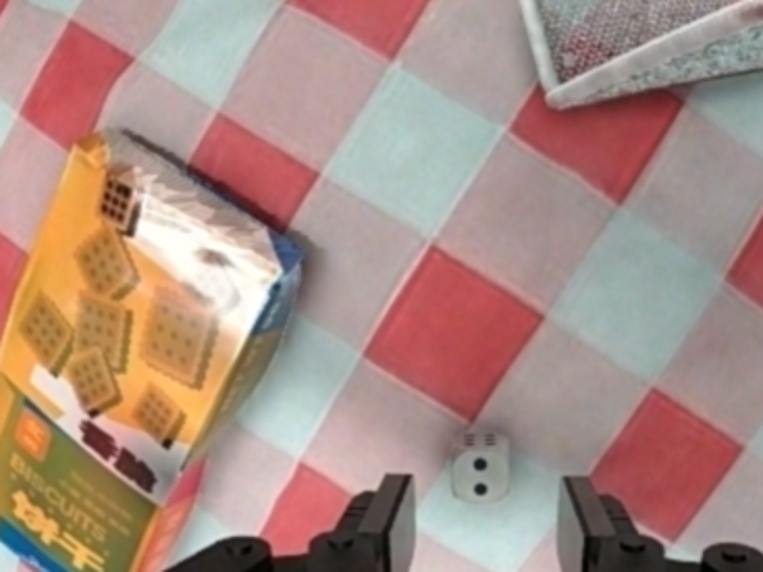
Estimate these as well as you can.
> Give the depth of the snack package relative to the camera. In centimeters, please. Tell me briefly.
About 17 centimeters.
